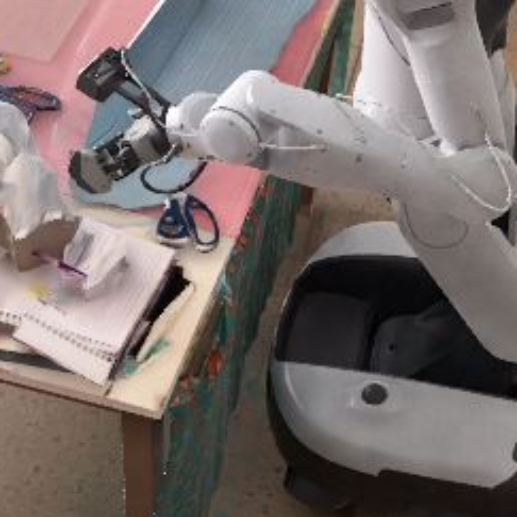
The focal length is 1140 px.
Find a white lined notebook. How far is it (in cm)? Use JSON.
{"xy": [20, 328], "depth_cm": 145.2}
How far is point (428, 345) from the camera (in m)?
2.24
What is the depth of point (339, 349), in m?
2.27
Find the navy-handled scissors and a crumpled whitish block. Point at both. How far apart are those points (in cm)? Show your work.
Navy-handled scissors: pixel (184, 218), depth ~ 165.9 cm
Crumpled whitish block: pixel (96, 254), depth ~ 152.9 cm
Difference in the image plane ~ 10.8 cm
Depth difference = 165.9 - 152.9 = 13.0 cm
Total distance = sqrt(difference in the image plane**2 + depth difference**2) = sqrt(10.8**2 + 13.0**2) = 16.9 cm
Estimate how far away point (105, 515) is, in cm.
220.2
